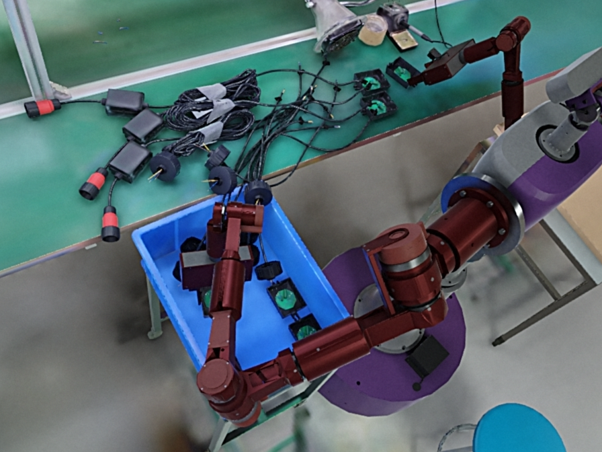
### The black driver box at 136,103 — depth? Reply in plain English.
In camera coordinates, the black driver box at 136,103 has a depth of 1.42 m.

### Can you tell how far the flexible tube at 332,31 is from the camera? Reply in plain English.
The distance between the lens and the flexible tube at 332,31 is 1.55 m.

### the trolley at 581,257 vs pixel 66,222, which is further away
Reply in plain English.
Between the trolley at 581,257 and pixel 66,222, the object deeper in the scene is the trolley at 581,257.

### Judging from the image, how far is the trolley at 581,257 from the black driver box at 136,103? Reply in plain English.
The trolley at 581,257 and the black driver box at 136,103 are 1.40 m apart.

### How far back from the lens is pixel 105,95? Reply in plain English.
Pixel 105,95 has a depth from the camera of 1.46 m.

